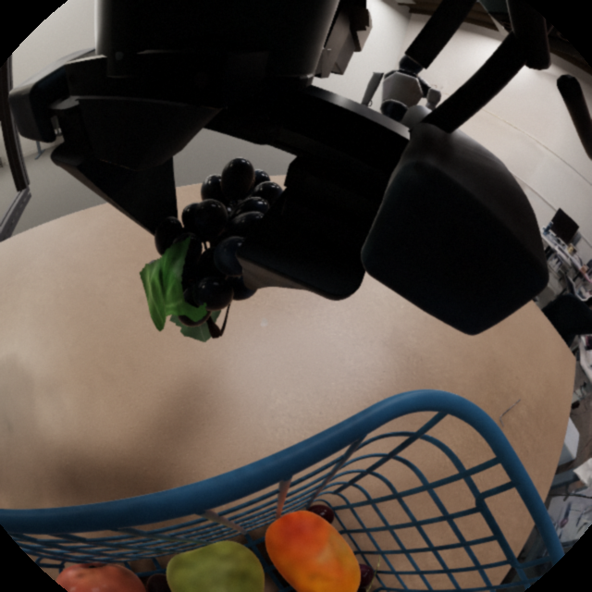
the spot at pixel (128, 309) compared to the blue plastic basket at (264, 474), nearer - The blue plastic basket at (264, 474).
foreground pick, the orange fruit at (314, 568) vs the spot at pixel (121, 229) - The orange fruit at (314, 568).
depth at the black grapes at (230, 214) - 13cm.
the spot at pixel (329, 311) depth - 35cm.
depth excess of the spot at pixel (190, 193) over the spot at pixel (453, 106) - 45cm.
the spot at pixel (403, 402)-to-spot at pixel (34, 322) depth gap - 13cm.
